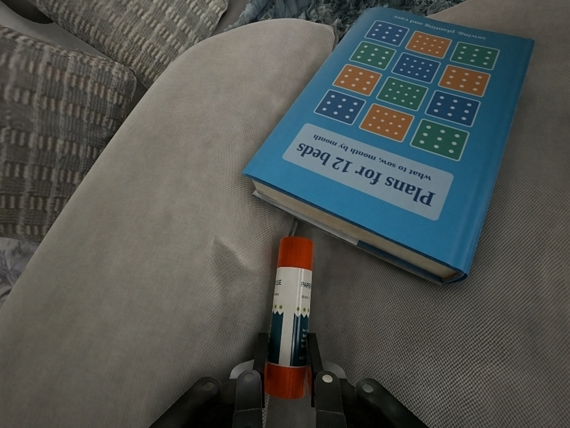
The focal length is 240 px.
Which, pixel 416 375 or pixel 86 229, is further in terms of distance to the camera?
pixel 86 229

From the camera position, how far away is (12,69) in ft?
1.569

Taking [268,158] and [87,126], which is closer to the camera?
[268,158]

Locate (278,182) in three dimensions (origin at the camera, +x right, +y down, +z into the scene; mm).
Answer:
(-5, -23, 173)

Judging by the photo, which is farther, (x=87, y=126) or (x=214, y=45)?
(x=87, y=126)

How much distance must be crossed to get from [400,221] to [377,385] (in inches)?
3.58

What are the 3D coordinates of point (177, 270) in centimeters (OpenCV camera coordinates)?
(-7.4, 3.9, 16.5)

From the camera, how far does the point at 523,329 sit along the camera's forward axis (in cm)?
14.4

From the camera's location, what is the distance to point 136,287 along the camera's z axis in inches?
6.23

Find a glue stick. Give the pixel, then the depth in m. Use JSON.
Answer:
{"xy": [284, 327], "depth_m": 0.158}

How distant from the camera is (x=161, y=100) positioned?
28.5 cm

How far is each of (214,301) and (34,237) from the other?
0.658 m

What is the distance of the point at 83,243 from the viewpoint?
191mm

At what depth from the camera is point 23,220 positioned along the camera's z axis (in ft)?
1.710

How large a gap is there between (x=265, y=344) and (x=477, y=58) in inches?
11.33

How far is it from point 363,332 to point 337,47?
25.8 cm

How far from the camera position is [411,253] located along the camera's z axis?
6.20 inches

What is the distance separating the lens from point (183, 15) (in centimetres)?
80.0
